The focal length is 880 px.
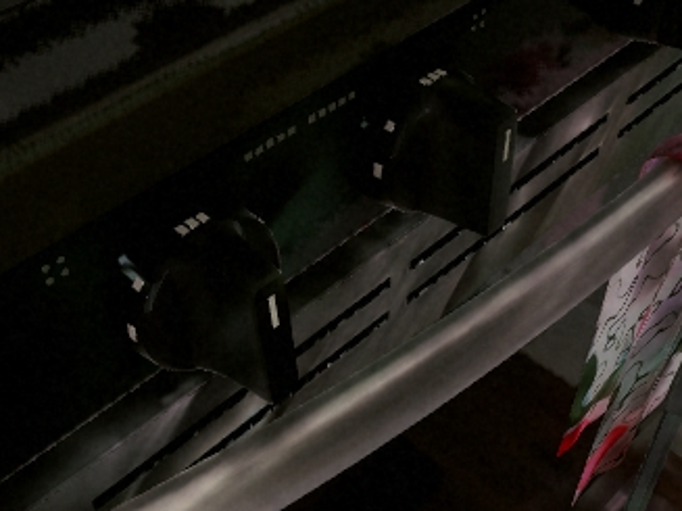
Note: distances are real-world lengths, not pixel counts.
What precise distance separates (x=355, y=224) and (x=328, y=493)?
0.163 metres

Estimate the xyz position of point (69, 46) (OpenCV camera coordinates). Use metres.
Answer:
(-0.064, -0.049, 0.208)

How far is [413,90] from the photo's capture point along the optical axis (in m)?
0.278

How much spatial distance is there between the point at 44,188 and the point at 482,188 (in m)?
0.143

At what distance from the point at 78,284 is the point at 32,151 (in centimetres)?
5.2

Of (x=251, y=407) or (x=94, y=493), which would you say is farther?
(x=251, y=407)

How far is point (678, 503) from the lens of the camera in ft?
3.679

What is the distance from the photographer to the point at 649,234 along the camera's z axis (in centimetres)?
38.9

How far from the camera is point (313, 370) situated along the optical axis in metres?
0.340

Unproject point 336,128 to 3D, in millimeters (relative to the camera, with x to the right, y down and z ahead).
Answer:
(-1, -39, 275)

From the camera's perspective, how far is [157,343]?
237mm

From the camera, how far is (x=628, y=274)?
461 mm

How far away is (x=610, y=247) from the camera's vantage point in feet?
1.187

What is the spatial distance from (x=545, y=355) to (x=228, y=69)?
39.2 centimetres

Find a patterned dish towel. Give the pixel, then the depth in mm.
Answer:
(626,330), 517 mm

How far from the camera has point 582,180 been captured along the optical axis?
441 millimetres

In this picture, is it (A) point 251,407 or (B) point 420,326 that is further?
(B) point 420,326

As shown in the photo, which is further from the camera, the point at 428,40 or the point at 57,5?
the point at 428,40
